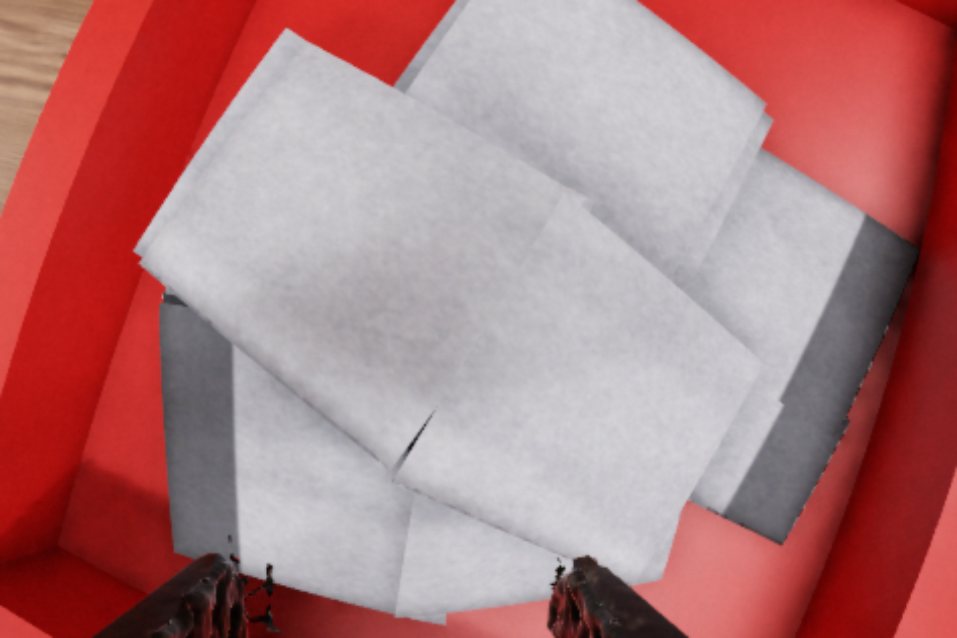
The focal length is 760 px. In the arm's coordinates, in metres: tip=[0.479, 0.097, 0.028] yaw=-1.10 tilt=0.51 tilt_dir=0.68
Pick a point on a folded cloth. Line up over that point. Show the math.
Folded cloth: at (463, 330)
Spot straight below the gripper: (455, 506)
Gap right in the image: about 0.002 m
Gap up in the image: about 0.042 m
Image right, in the arm's axes = (cos(yaw), sin(yaw)) = (cos(-1.10), sin(-1.10)) = (0.454, -0.891)
Image up, in the arm's axes = (-sin(yaw), cos(yaw)) = (0.891, 0.454)
Move = gap right * image right + gap up * image up = 0.002 * (0.454, -0.891) + 0.042 * (0.891, 0.454) = (0.038, 0.017) m
New position = tip + move = (0.479, 0.097) + (0.038, 0.017) = (0.517, 0.114) m
Distance to move = sqrt(0.038^2 + 0.017^2) = 0.042 m
Already lined up (within 0.02 m)? 0.042 >= 0.02, so no
